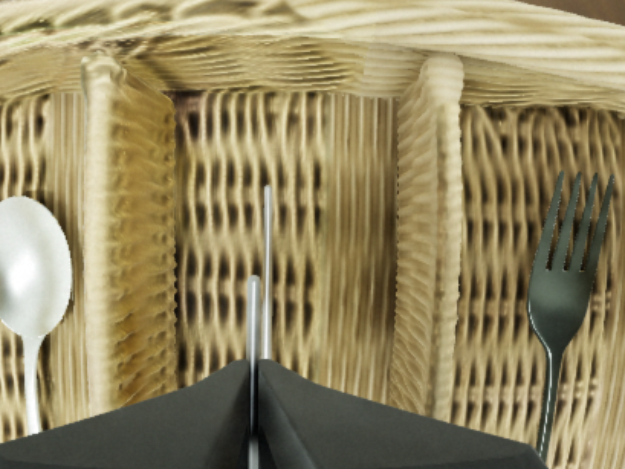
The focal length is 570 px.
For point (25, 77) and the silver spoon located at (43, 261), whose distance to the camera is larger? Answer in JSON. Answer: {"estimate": "silver spoon located at (43, 261)"}
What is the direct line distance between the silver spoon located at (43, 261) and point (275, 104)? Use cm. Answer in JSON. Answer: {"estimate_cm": 10.0}
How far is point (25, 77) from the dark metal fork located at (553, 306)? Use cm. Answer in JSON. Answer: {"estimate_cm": 19.2}
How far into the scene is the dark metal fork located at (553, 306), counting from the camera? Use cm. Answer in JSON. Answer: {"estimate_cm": 18.3}
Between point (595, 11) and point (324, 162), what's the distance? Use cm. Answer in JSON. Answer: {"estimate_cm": 12.3}
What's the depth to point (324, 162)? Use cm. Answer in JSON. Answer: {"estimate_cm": 18.5}
